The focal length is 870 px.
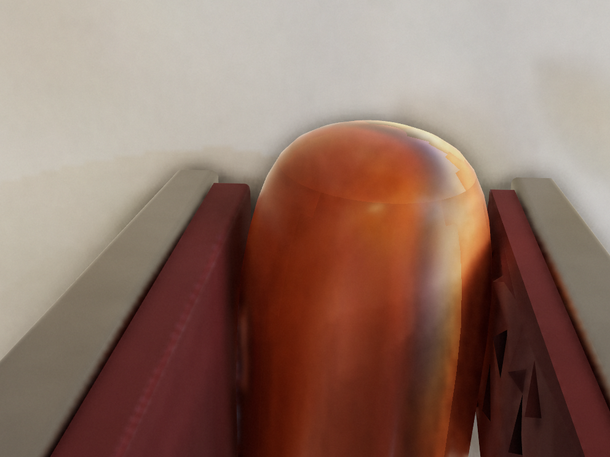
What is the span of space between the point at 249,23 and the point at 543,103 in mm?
26

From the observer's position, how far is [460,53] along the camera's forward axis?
7.3 cm

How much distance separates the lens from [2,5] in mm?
75

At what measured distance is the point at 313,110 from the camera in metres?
0.075

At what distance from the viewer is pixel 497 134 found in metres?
0.076

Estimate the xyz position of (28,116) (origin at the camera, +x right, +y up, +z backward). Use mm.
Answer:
(-25, 10, -79)

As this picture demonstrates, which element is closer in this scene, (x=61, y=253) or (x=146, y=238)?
(x=146, y=238)

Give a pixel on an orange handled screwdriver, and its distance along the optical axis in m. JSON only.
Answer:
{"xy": [369, 406], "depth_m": 0.062}

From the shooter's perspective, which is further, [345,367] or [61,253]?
[61,253]

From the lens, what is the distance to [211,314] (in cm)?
5.9

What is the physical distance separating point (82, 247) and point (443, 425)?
38 mm

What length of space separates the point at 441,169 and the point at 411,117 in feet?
0.052

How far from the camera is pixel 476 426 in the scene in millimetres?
86

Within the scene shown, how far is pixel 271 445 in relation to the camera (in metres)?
0.066

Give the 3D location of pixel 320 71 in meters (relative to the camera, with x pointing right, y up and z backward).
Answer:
(0.001, 0.013, -0.074)

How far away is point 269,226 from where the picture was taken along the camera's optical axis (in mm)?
62
